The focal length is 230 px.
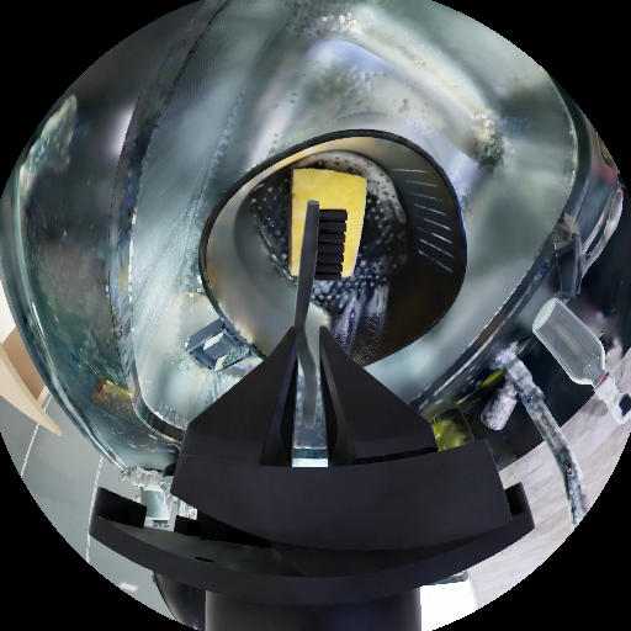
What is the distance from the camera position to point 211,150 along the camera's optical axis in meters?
0.15

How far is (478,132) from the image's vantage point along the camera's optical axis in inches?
7.02

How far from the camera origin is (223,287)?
0.19 meters

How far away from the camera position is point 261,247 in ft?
0.83

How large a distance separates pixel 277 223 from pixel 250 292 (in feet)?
0.27

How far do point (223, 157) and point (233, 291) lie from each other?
0.445ft

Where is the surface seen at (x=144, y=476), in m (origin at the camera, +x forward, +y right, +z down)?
(0.308, -0.359, 0.338)

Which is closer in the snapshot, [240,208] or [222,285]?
[222,285]

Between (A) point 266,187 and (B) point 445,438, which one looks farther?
(B) point 445,438

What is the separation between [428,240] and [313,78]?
215mm

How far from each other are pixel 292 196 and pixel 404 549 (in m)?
0.24

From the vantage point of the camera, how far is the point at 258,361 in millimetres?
367

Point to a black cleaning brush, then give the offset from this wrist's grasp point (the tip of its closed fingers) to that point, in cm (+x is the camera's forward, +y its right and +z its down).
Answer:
(319,243), offset (-3.7, 0.5, -3.6)

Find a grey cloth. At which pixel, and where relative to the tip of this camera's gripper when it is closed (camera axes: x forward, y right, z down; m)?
(136,477), offset (0.183, -0.378, 0.334)

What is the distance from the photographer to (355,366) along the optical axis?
7.1 cm

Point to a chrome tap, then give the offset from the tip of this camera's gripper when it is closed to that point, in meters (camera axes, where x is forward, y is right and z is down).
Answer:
(503, 361), offset (0.084, 0.219, 0.043)

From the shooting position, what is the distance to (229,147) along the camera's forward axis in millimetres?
173

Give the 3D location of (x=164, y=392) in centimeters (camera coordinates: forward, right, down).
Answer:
(24.5, -19.6, 10.0)

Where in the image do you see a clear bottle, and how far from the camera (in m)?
(567, 343), 0.132 m

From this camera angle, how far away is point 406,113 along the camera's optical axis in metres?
0.17

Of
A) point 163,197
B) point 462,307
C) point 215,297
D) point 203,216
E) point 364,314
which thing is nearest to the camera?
point 163,197
